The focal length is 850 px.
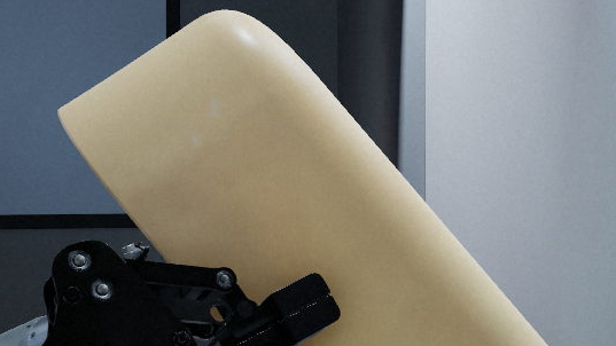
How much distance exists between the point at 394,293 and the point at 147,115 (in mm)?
100

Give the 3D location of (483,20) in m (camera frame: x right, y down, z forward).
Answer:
(0.301, -0.263, 1.460)

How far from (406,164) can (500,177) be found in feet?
2.509

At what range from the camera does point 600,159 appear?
98.5 centimetres

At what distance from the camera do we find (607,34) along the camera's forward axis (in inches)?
38.15

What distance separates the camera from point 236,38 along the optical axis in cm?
28.8

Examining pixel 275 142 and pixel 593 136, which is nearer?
pixel 275 142

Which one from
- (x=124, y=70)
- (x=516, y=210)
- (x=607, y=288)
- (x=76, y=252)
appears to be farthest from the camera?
(x=516, y=210)

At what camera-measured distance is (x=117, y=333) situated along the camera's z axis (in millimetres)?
225

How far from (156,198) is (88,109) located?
0.146 feet

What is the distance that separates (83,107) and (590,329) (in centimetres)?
85.3

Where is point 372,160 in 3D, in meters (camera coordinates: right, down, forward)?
(0.021, -0.004, 0.282)

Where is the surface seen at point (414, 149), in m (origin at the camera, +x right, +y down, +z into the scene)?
(0.254, -0.056, 2.024)

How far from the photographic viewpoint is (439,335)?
27.5cm

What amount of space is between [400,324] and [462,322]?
2.0 cm

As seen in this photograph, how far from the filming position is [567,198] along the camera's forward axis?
1.083 metres

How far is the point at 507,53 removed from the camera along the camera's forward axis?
1327 millimetres

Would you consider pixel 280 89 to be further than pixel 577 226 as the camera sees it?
No

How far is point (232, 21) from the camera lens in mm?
296

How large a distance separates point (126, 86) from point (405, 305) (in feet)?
0.396

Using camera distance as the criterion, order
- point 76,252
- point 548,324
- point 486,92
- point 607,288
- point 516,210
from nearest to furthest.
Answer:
point 76,252 → point 607,288 → point 548,324 → point 516,210 → point 486,92

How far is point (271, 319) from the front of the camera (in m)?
0.250

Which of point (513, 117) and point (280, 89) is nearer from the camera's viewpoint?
point (280, 89)
